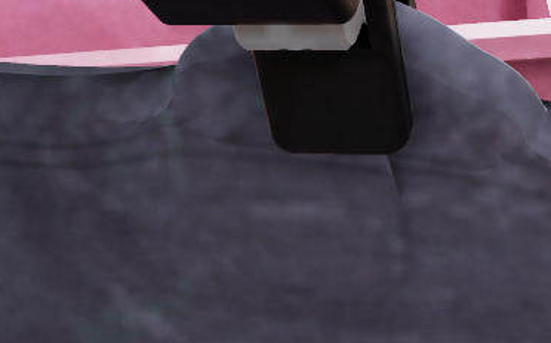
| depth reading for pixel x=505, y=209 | 0.34 m |
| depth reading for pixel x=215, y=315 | 0.38 m |
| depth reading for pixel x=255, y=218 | 0.36 m |
